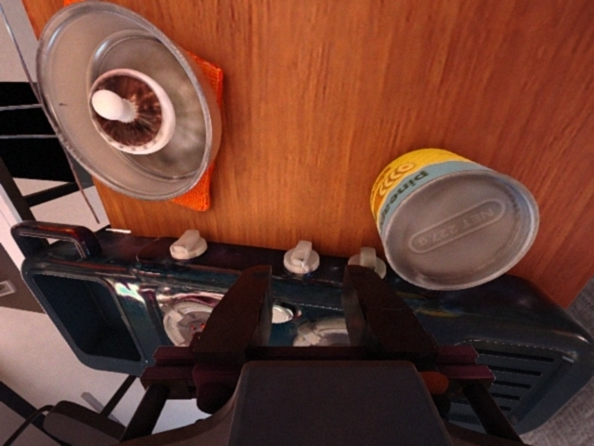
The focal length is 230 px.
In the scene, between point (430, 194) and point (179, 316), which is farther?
point (179, 316)

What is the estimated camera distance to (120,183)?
152 millimetres

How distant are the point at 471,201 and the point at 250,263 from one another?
14.2cm

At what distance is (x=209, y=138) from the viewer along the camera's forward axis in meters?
0.13

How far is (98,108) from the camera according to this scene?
112mm

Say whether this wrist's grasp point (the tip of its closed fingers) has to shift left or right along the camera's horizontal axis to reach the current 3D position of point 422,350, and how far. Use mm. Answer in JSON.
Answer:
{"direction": "right", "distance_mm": 28}

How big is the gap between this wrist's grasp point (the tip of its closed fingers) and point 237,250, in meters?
0.10

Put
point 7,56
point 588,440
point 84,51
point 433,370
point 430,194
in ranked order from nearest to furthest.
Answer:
point 433,370 < point 430,194 < point 84,51 < point 588,440 < point 7,56

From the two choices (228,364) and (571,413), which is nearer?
(228,364)

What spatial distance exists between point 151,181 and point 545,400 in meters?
0.33

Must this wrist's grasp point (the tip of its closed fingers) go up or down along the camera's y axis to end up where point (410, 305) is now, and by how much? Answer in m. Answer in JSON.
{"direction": "down", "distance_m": 0.027}

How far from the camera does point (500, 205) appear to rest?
4.26 inches

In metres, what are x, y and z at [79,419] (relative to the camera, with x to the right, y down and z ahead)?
(-1.108, 1.000, 1.177)

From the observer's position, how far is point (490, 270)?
0.12 meters

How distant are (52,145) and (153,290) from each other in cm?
44.6

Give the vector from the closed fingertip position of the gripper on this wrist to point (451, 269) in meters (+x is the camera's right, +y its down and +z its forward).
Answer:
(0.080, -0.001, 0.018)

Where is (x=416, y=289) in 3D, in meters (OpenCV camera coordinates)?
(0.081, 0.045, 0.156)

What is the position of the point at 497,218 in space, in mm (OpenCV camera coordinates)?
(97, -2, 111)

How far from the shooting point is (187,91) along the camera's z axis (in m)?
0.14

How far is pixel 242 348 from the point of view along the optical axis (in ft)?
0.20

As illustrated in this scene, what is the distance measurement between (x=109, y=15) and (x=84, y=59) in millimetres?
44

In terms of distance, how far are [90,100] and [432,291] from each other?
0.24 meters

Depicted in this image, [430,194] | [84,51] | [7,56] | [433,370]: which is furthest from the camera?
[7,56]

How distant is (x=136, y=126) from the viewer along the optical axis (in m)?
0.13

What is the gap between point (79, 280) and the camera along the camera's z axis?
0.23 meters

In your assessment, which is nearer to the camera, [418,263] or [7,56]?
[418,263]

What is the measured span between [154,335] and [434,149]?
0.880ft
